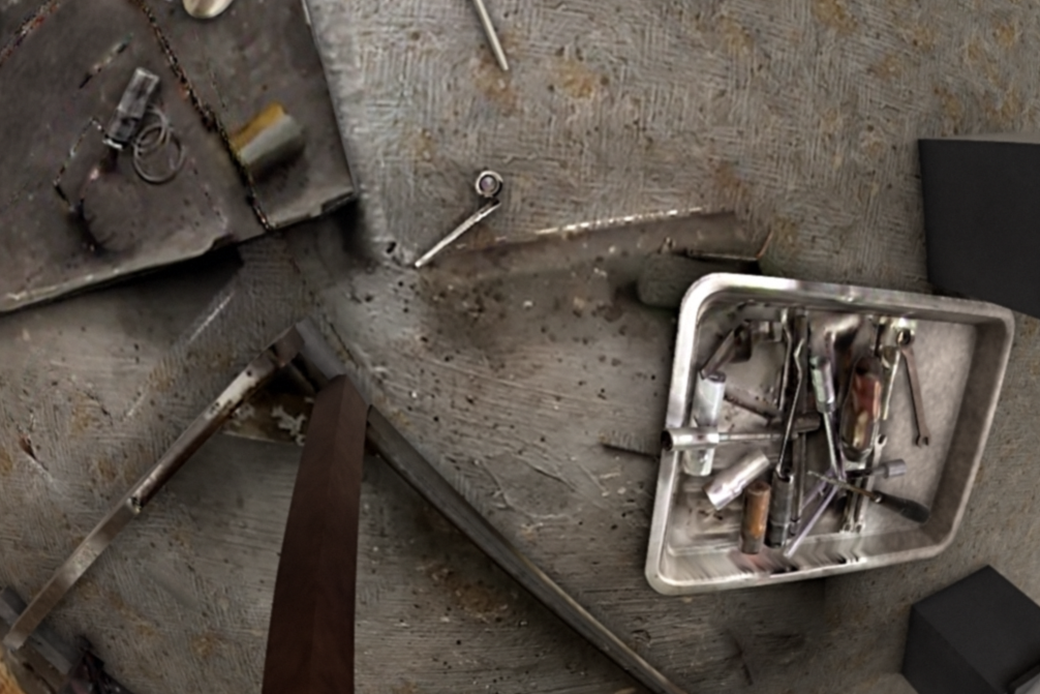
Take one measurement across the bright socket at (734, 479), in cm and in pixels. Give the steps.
Real size ≈ 6.2 cm
Edges: (709, 498), (765, 456)
Size in pixels = sqrt((765 - 709)^2 + (498 - 456)^2) = 70 px
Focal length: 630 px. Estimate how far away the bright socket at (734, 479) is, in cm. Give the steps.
Depth = focal length * real size / size in pixels = 630 * 6.2 / 70 = 55.8 cm
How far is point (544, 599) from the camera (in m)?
0.526
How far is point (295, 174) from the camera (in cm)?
38.8
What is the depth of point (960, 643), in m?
0.629
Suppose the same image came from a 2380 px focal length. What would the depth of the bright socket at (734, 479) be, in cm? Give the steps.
Depth = focal length * real size / size in pixels = 2380 * 6.2 / 70 = 210.8 cm
